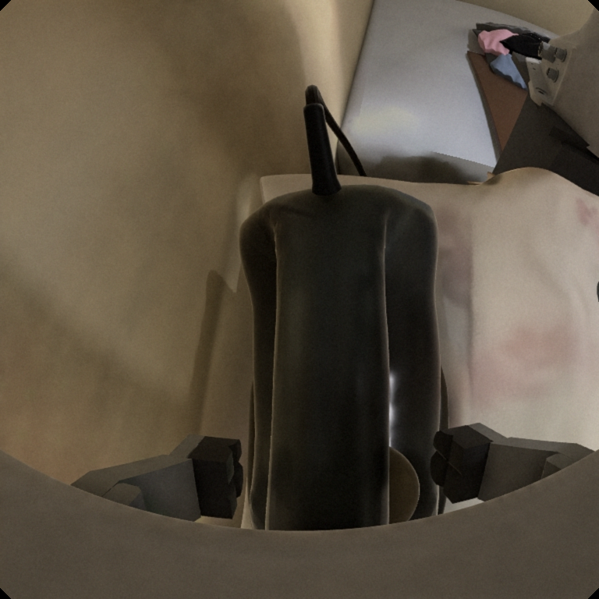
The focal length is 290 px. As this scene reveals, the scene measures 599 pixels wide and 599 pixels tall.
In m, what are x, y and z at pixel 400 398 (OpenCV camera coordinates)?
(0.044, 0.043, 0.116)

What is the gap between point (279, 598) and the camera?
1.4 centimetres

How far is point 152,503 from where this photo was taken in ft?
0.144

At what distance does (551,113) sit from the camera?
6.51 inches

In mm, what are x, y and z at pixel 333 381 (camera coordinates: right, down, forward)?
(9, 21, 72)

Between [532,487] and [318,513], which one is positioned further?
[318,513]

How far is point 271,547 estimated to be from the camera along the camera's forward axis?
22 mm

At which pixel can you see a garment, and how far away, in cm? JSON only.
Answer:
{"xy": [489, 44], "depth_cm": 53.4}

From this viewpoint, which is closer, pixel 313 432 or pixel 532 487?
pixel 532 487

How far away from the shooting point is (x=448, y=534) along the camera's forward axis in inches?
0.80

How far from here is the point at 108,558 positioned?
1.5 centimetres

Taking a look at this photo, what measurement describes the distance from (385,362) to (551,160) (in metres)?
0.306

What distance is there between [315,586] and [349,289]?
0.242 feet

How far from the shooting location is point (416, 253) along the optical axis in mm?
121

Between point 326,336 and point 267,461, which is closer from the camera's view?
point 326,336

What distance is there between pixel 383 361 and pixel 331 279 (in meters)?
0.028

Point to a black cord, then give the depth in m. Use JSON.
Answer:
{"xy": [310, 93], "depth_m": 0.101}

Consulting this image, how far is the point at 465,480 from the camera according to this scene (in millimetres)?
55

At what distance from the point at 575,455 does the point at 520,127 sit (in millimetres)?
423
